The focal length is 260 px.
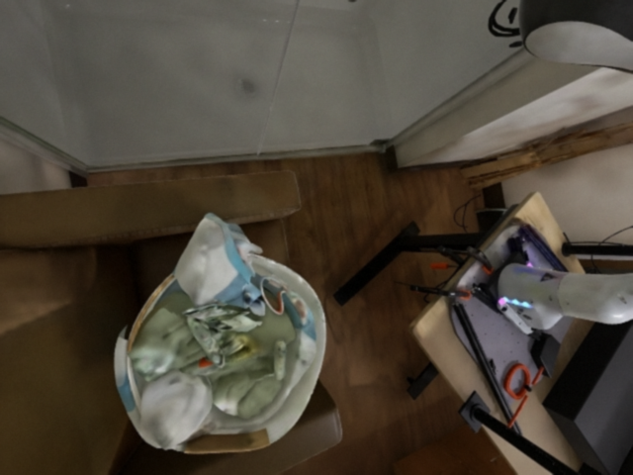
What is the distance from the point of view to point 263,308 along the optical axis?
58.8 centimetres

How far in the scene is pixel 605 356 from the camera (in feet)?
2.810

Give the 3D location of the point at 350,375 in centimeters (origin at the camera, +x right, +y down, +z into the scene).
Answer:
(19.8, 80.1, 148.7)

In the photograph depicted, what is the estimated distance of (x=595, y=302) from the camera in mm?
571

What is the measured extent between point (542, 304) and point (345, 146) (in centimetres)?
116.0

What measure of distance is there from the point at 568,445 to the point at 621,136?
1.268m

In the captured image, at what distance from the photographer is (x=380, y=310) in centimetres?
156.4

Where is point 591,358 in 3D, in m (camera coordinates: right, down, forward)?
(0.942, 0.414, 0.876)

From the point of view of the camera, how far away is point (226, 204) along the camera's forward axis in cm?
62.0

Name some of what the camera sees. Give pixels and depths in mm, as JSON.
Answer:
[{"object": "black angular block", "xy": [540, 355], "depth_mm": 812}]

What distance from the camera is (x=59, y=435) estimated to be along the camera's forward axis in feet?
1.587

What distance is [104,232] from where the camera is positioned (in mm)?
537

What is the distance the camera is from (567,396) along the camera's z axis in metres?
0.837

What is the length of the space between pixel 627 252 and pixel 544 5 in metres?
0.959

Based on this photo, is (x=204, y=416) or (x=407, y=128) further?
(x=407, y=128)

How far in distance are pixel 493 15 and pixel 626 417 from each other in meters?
1.307

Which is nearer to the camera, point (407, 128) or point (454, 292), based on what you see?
point (454, 292)

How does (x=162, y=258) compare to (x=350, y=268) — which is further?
(x=350, y=268)
